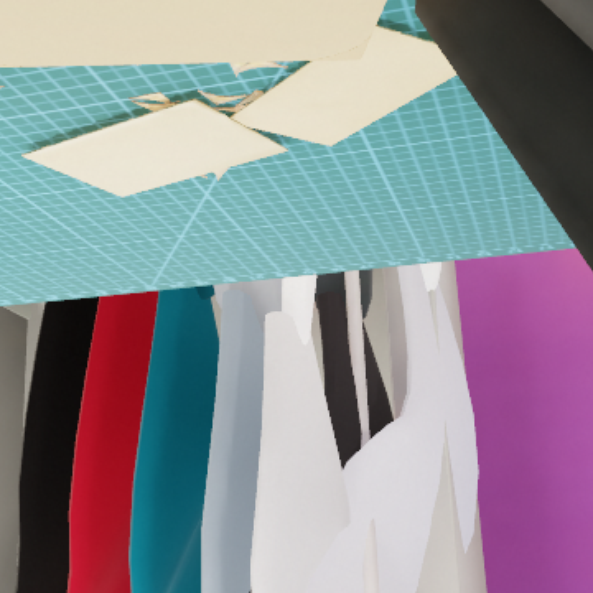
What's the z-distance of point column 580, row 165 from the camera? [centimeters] 8.4 centimeters
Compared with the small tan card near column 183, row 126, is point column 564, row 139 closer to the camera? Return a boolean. true
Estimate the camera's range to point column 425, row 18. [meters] 0.123 meters
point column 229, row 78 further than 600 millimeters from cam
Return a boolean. false
